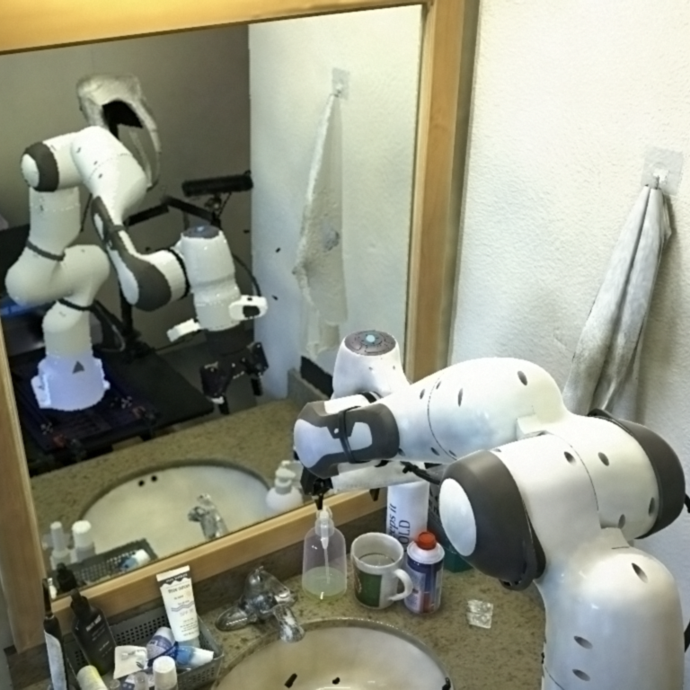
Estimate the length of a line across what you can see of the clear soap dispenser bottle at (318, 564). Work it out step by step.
True size ≈ 7.8 cm
Edge pixels: (302, 564), (346, 564)
Size in the image = 346 - 302 = 44 px
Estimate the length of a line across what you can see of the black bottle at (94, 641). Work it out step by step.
True size ≈ 5.5 cm
Edge pixels: (80, 649), (111, 633)
Size in the image = √((111 - 80)² + (649 - 633)²) = 35 px
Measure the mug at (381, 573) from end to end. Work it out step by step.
True size ≈ 13.1 cm
Edge pixels: (377, 532), (385, 607)
Size in the image = √((385 - 377)² + (607 - 532)²) = 75 px
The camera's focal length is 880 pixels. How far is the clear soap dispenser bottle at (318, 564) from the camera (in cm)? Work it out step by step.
Distance from the camera = focal length · true size / size in the image = 880 · 7.8 / 44 = 156.0 cm
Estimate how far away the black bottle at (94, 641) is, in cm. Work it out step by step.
Distance from the camera = focal length · true size / size in the image = 880 · 5.5 / 35 = 138.3 cm
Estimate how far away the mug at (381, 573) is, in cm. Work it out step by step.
Distance from the camera = focal length · true size / size in the image = 880 · 13.1 / 75 = 153.7 cm
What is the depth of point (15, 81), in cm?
108.3
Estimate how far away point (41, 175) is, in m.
1.145
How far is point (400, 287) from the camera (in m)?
1.525
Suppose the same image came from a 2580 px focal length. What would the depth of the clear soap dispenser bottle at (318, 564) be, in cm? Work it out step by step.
Distance from the camera = focal length · true size / size in the image = 2580 · 7.8 / 44 = 457.4 cm
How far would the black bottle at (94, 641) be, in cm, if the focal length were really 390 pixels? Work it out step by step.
Distance from the camera = focal length · true size / size in the image = 390 · 5.5 / 35 = 61.3 cm
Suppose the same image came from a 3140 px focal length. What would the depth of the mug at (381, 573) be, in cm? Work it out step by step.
Distance from the camera = focal length · true size / size in the image = 3140 · 13.1 / 75 = 548.5 cm
